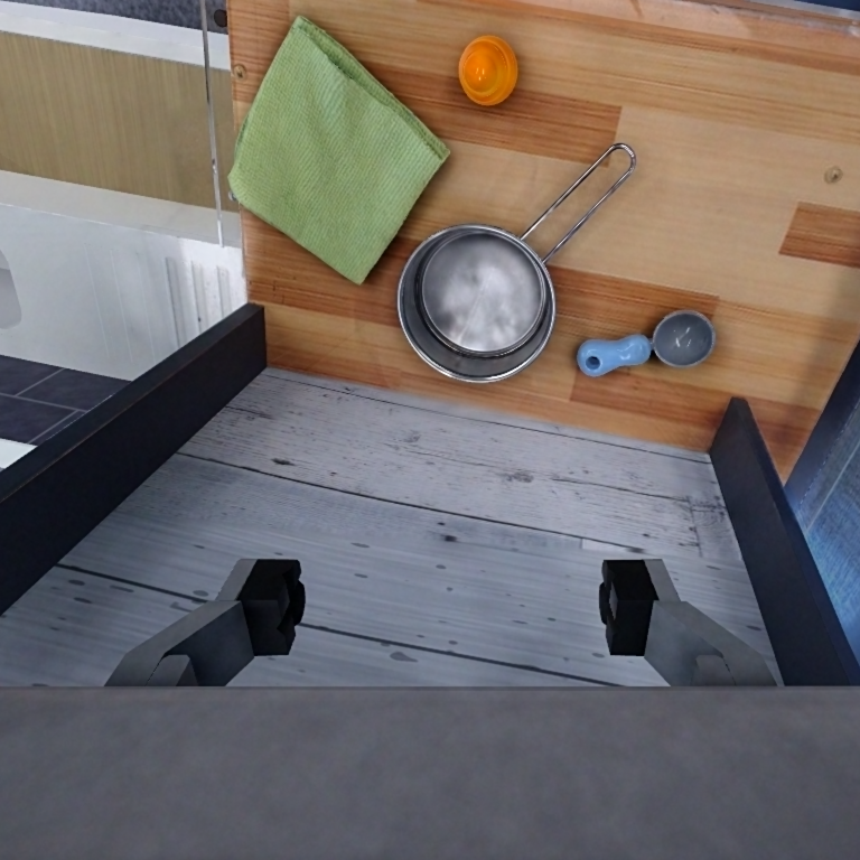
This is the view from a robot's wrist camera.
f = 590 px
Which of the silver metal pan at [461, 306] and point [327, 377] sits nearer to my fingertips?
the silver metal pan at [461, 306]
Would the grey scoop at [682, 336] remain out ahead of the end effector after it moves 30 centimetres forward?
no
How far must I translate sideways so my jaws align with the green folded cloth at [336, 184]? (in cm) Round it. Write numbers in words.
left: eight centimetres
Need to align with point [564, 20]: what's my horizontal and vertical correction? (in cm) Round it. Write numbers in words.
right: five centimetres, up: sixteen centimetres
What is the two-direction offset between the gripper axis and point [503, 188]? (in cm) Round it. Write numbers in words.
right: two centimetres, up: seven centimetres
